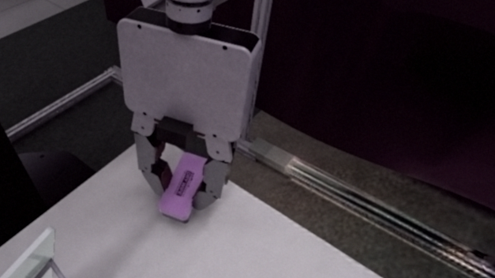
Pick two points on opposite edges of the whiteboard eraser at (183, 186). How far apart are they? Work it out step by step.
Actual span ≈ 11.0 cm
Edge pixels: (171, 218), (196, 155)
Span in the image = √((196 - 171)² + (218 - 155)²) = 68 px
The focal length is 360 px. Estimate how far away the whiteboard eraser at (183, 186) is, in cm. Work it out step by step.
Depth = focal length · actual span / span in the image = 360 · 11.0 / 68 = 58.2 cm
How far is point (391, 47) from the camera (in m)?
1.156
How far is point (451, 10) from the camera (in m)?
1.022
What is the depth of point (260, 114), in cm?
168.2
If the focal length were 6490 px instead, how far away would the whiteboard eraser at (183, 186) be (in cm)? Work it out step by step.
Depth = focal length · actual span / span in the image = 6490 · 11.0 / 68 = 1049.9 cm
